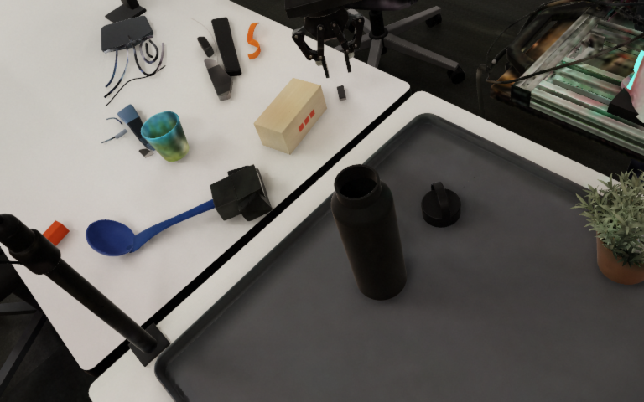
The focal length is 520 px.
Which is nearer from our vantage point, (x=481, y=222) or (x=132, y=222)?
(x=481, y=222)

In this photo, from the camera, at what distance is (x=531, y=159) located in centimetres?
84.9

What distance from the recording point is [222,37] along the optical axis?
1238 mm

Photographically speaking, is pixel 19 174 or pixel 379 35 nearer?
pixel 19 174

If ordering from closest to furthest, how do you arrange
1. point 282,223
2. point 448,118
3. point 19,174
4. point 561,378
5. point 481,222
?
point 561,378 < point 481,222 < point 282,223 < point 448,118 < point 19,174

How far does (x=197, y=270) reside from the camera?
0.86 m

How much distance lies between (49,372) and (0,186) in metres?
0.83

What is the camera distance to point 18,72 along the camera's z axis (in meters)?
1.36

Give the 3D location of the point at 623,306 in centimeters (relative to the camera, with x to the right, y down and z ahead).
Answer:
(38.9, 13.7, 67.7)

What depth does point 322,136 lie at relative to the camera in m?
0.99

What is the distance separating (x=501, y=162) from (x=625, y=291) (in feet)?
0.89

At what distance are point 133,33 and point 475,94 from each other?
1269mm

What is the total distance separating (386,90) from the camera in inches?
40.54

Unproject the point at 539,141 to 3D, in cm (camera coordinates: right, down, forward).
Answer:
(75.3, -20.5, 181.8)

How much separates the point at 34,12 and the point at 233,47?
0.75 meters

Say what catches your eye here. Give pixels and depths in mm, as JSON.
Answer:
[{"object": "wooden box", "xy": [309, 101], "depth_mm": 974}, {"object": "teal green cup", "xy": [170, 143], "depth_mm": 988}, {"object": "long black bar", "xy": [225, 52], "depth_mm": 1197}, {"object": "potted plant", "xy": [624, 216], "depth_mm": 625}, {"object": "black flask", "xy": [362, 199], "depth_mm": 577}]

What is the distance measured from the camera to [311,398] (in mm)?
689

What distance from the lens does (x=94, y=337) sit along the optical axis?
2.720ft
